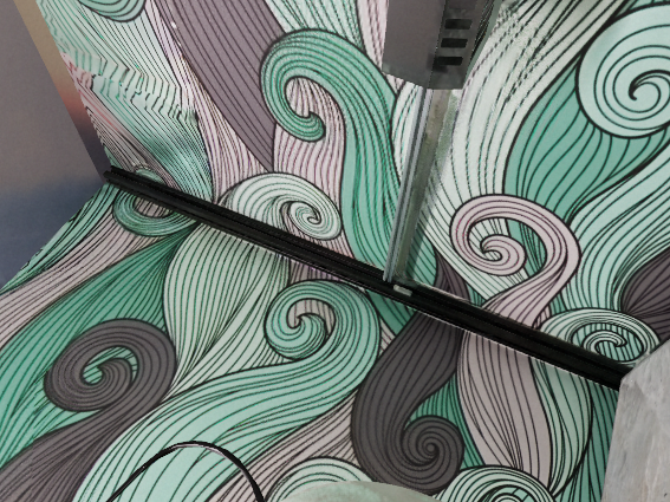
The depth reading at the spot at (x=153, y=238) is 94.6 cm.
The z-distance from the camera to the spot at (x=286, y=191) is 84.1 cm.
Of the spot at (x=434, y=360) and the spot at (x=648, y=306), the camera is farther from the spot at (x=434, y=360).
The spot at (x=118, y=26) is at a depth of 73.6 cm.
